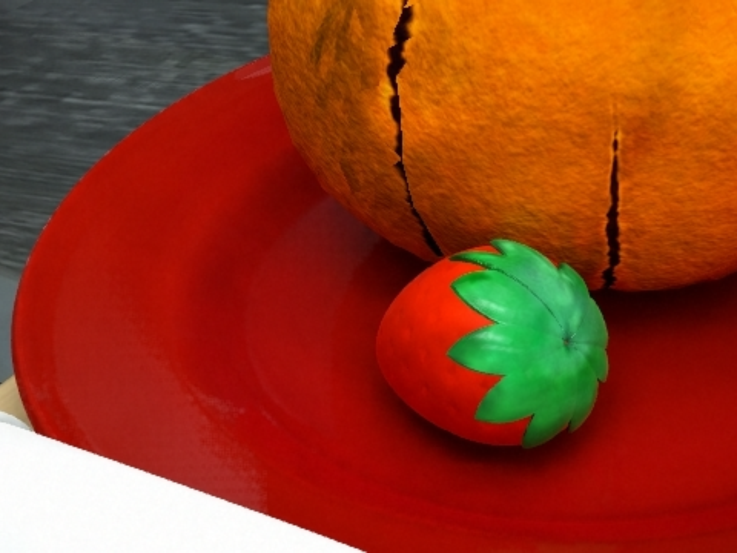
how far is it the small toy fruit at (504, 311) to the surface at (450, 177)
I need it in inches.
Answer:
1.2 inches
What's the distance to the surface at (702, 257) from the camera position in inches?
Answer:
10.1 inches
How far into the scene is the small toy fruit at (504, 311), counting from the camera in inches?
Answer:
9.1 inches
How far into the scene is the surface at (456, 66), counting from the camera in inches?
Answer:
9.2 inches
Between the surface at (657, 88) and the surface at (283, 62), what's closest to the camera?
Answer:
the surface at (657, 88)
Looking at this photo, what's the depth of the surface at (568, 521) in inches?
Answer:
9.2 inches
